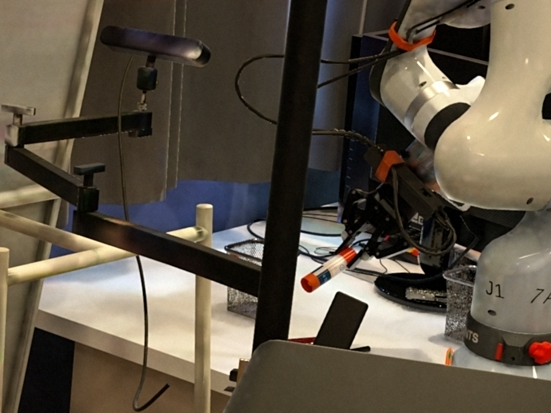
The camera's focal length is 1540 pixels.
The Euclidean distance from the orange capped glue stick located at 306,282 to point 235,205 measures 0.71 m.
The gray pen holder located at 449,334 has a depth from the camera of 2.51 m.
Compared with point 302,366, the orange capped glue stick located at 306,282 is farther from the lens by 0.85 m.
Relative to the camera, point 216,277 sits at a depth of 1.67 m.
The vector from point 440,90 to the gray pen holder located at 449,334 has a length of 0.46 m.
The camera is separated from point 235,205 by 3.08 m.
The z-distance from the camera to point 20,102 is 2.06 m.
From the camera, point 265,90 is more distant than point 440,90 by 0.58 m.
